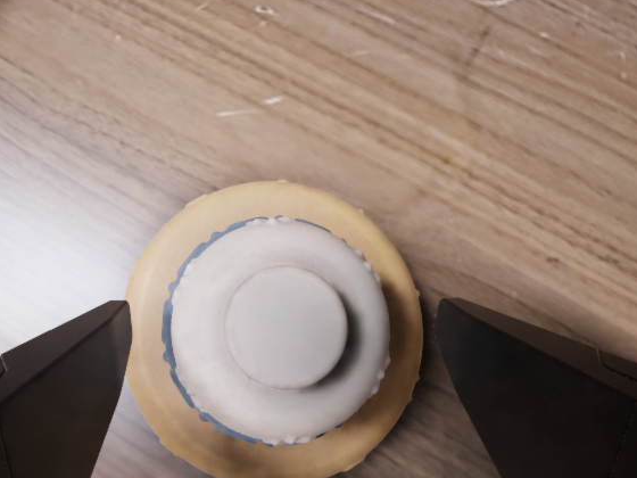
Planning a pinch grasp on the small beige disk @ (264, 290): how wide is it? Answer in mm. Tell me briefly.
Probably around 49 millimeters.

